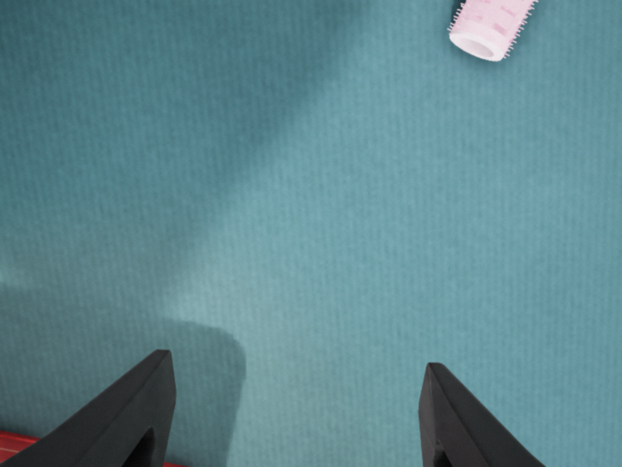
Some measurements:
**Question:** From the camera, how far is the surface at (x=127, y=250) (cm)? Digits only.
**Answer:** 20.8

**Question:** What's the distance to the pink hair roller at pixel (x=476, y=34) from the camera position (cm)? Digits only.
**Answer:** 17.4

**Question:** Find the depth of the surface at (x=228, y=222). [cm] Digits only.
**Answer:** 20.6

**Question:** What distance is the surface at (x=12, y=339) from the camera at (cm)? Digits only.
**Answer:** 21.5

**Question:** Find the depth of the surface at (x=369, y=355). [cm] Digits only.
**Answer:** 21.7

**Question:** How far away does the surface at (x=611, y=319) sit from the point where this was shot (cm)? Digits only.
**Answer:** 21.4

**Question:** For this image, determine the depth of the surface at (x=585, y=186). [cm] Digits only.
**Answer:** 20.4

